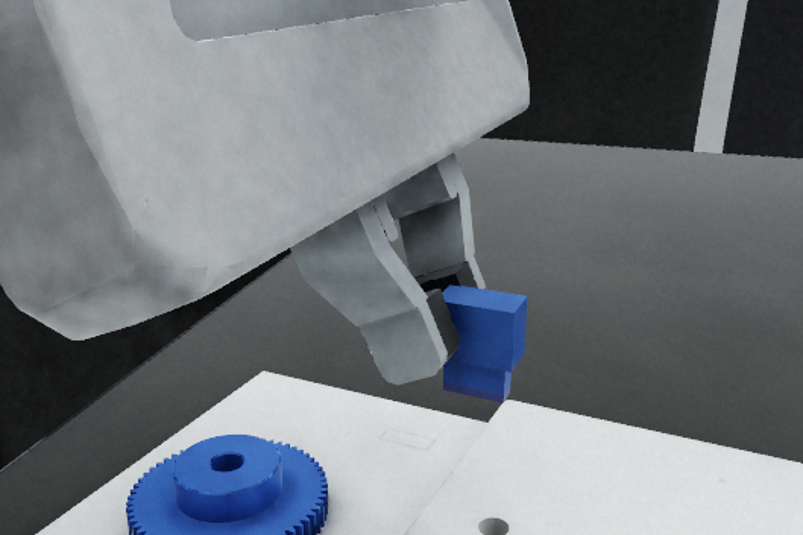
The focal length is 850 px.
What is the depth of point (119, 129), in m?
0.125
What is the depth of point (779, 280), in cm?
50.2
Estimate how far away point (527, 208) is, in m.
0.642
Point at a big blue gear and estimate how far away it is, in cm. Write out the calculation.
Position in the image: (211, 499)
Edge pixels: (126, 515), (327, 498)
Size in pixels = √((327 − 126)² + (515 − 498)²) = 202 px
True size ≈ 6.1 cm
Distance = focal length × true size / size in pixels = 850 × 6.1 / 202 = 25.7 cm
